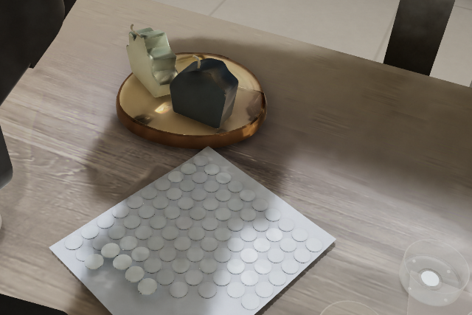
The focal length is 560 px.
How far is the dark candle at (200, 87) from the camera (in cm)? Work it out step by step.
True size ≈ 4.3 cm
Edges: (174, 77), (234, 100)
Apparent size = √((234 - 174)² + (100 - 77)²) = 64 px
Distance from the camera = focal length × true size / apparent size = 560 × 4.3 / 64 = 37.6 cm
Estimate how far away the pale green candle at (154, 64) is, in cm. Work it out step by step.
True size ≈ 5.1 cm
Edges: (145, 28), (162, 95)
Apparent size = √((162 - 145)² + (95 - 28)²) = 69 px
Distance from the camera = focal length × true size / apparent size = 560 × 5.1 / 69 = 41.4 cm
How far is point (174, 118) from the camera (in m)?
0.396
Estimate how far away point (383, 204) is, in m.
0.367
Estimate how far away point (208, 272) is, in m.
0.313
